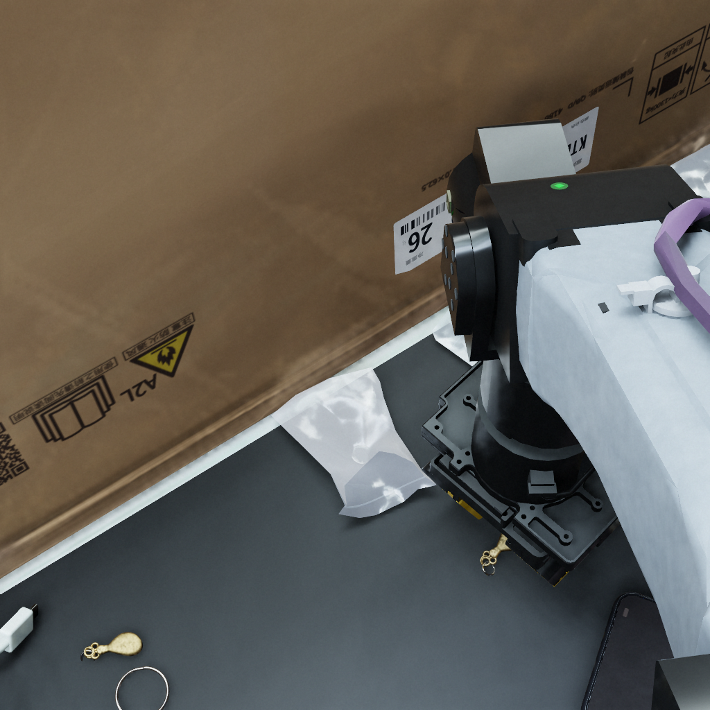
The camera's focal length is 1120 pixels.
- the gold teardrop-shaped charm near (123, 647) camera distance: 0.59 m
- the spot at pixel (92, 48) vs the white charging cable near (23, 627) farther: The white charging cable near (23, 627)
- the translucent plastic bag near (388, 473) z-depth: 0.64 m
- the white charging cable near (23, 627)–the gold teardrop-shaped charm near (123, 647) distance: 0.05 m
